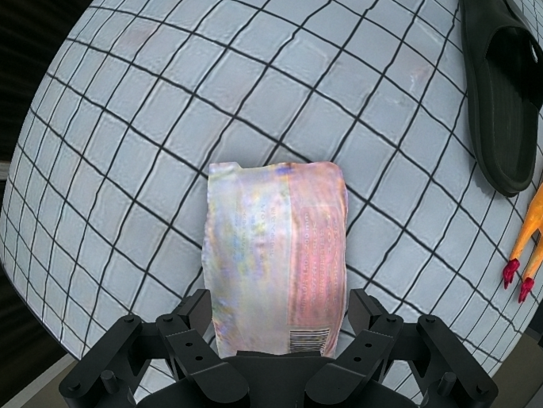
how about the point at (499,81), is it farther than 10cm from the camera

yes

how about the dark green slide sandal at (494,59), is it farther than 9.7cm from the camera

yes

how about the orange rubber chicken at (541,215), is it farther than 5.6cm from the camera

yes

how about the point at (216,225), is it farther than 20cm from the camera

no

